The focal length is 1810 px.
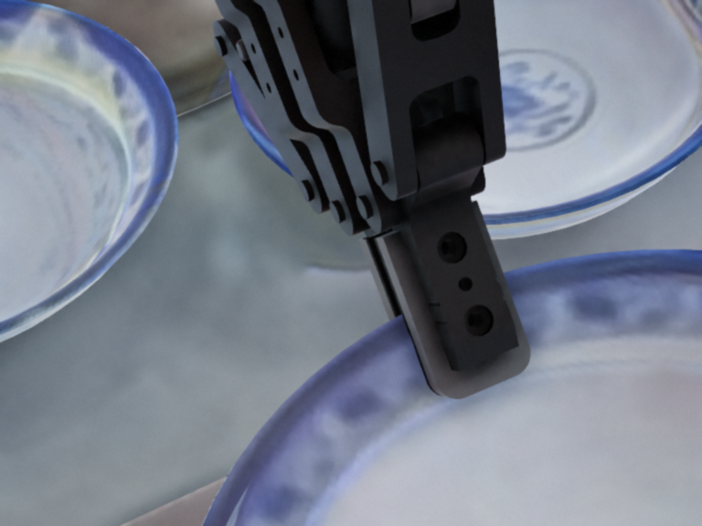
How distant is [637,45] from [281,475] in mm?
332

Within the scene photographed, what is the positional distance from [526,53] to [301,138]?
28.9cm

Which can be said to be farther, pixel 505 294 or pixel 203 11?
pixel 203 11

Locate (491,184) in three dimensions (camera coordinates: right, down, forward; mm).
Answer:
(48, -27, 619)

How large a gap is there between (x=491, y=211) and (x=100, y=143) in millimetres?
138

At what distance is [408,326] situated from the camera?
379 millimetres

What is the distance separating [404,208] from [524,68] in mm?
307

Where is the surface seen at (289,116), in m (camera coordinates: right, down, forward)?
(-0.013, -0.031, 0.382)

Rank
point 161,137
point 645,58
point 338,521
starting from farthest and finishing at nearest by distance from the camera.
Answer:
point 645,58 > point 161,137 > point 338,521

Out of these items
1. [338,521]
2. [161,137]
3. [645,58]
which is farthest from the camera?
[645,58]

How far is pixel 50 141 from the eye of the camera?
640 mm

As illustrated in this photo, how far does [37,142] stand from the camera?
0.643 metres

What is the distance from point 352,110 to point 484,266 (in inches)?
1.66

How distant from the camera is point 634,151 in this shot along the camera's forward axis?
0.615 m

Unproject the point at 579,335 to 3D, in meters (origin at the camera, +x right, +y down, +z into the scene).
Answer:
(0.049, 0.016, 0.388)

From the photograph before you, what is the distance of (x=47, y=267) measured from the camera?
60.1cm

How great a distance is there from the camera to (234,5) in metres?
0.381

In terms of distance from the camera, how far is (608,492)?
385 millimetres

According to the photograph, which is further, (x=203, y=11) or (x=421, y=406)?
(x=203, y=11)

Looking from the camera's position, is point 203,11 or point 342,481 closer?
point 342,481

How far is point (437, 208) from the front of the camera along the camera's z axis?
0.366 m

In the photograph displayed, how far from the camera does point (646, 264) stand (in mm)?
384

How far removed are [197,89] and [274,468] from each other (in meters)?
0.333
